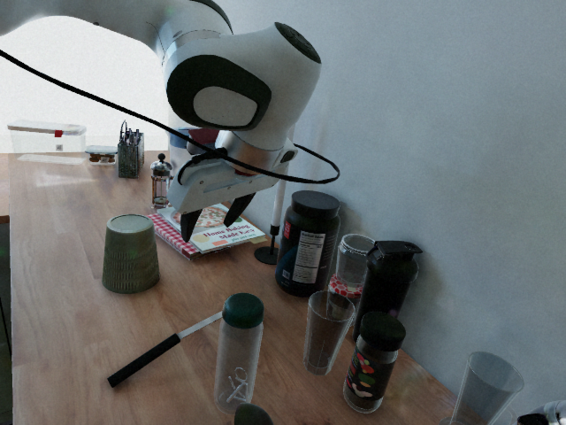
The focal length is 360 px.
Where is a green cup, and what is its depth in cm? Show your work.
Pixel: (122, 263)
Edges: (131, 214), (131, 293)
Apparent size = 293 - 214 = 79 px
Physical size ≈ 17.5 cm
Distance from the camera = focal length × physical size / apparent size = 360 × 17.5 / 79 = 79.7 cm
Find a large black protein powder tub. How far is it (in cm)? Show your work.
Pixel: (293, 268)
Edges: (278, 248), (332, 257)
Apparent size = √((332 - 278)² + (257 - 248)²) = 55 px
Physical size ≈ 12.6 cm
Distance from the camera = focal length × physical size / apparent size = 360 × 12.6 / 55 = 82.5 cm
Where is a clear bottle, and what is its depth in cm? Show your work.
Pixel: (239, 382)
Edges: (216, 365), (256, 368)
Apparent size = √((256 - 216)² + (368 - 365)²) = 40 px
Physical size ≈ 5.8 cm
Distance from the camera = focal length × physical size / apparent size = 360 × 5.8 / 40 = 52.2 cm
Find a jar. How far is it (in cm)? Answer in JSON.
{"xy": [359, 382], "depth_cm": 57.4}
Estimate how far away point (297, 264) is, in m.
0.818
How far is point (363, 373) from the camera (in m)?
0.566
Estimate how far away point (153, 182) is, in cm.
116.2
